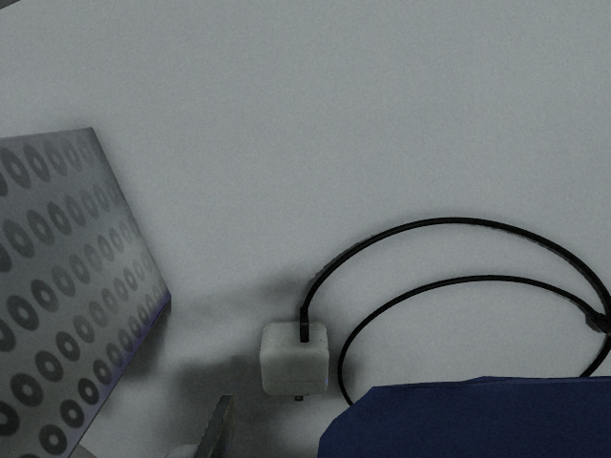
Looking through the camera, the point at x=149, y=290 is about 15.3cm away.
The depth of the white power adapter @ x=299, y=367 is 16.7cm.
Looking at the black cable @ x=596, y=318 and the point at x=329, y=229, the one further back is the black cable @ x=596, y=318.
